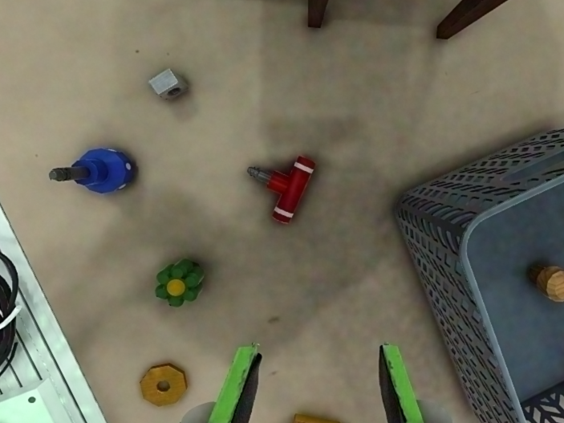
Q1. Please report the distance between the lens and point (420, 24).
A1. 21.7 centimeters

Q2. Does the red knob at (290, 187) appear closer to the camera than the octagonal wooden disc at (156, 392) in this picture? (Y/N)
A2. Y

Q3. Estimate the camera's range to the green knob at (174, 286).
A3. 25.4 centimeters

